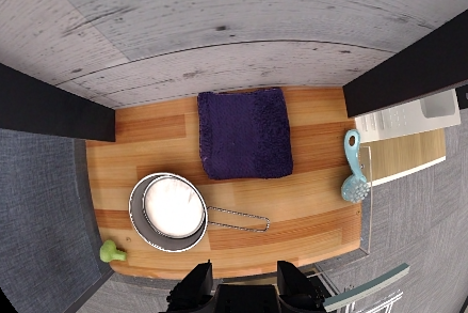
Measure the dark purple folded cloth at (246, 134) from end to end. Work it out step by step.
Actual size: about 10.9 cm
Opposite edges: (199, 137), (289, 132)
Size in pixels = sqrt((289 - 199)^2 + (137 - 132)^2) = 90 px
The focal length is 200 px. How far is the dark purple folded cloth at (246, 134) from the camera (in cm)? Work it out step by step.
Depth = focal length * actual size / size in pixels = 200 * 10.9 / 90 = 24.2 cm
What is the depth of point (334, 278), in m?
0.813
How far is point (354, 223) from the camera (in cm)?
24.5
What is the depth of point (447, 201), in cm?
90.0
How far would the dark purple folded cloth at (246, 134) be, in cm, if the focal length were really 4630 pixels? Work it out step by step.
Depth = focal length * actual size / size in pixels = 4630 * 10.9 / 90 = 560.7 cm
